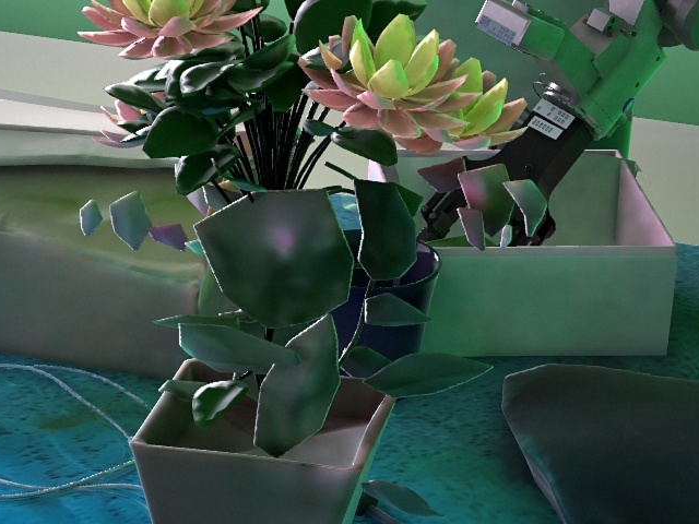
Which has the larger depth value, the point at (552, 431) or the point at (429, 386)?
The point at (552, 431)
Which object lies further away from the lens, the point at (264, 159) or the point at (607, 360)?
The point at (607, 360)
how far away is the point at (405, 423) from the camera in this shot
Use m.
About 1.76m
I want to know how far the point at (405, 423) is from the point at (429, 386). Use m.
About 0.38m
